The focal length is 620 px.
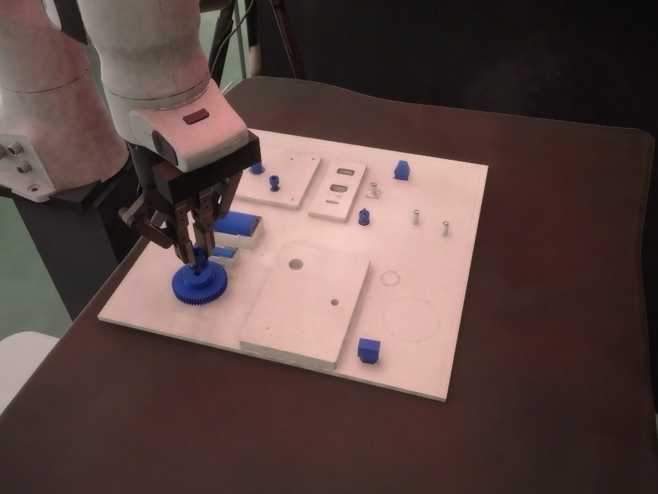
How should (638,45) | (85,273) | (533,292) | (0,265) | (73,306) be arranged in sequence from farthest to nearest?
1. (0,265)
2. (638,45)
3. (73,306)
4. (85,273)
5. (533,292)

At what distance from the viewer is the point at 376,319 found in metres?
0.674

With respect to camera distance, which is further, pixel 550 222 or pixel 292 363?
pixel 550 222

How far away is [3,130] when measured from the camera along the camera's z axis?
0.794 metres

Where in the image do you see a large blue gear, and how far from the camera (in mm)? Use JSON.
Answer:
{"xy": [211, 285], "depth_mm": 700}

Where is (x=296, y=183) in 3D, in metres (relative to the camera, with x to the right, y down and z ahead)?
(-0.044, -0.085, 0.831)

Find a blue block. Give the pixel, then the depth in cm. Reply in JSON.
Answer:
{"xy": [370, 349], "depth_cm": 61.4}

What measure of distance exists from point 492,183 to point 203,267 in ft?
1.347

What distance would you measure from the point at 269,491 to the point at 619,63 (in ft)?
3.487

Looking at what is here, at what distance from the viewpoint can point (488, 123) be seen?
3.085 ft

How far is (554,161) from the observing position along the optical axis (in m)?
0.874

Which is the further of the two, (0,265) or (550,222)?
(0,265)

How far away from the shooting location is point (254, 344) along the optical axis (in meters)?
0.638

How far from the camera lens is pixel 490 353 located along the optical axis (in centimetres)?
64.8

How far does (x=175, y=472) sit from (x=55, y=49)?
0.497 meters

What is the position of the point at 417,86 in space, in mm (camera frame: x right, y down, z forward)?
(238, -432, 1678)

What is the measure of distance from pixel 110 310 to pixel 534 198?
0.547m

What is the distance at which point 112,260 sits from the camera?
2.963 ft

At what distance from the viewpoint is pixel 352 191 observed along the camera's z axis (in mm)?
816

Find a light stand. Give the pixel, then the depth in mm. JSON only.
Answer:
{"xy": [227, 14], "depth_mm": 1042}
